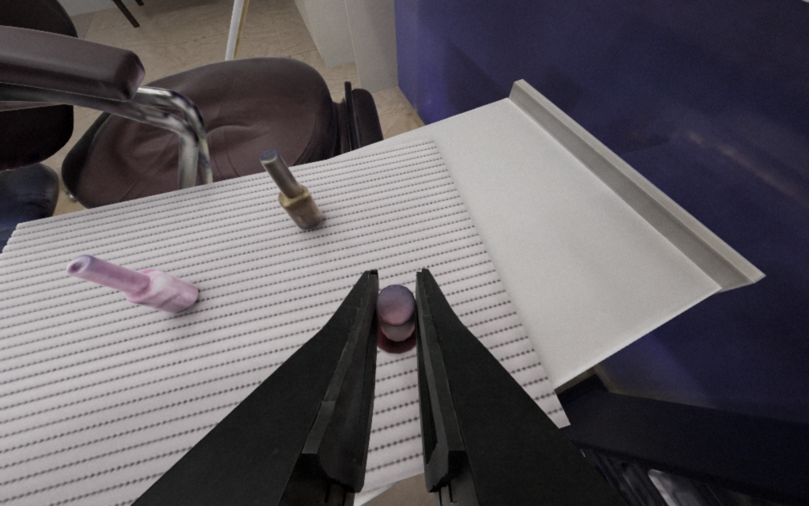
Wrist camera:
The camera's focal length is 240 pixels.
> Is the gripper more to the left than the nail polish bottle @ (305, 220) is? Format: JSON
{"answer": false}
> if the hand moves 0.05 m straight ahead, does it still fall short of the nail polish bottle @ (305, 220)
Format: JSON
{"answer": true}
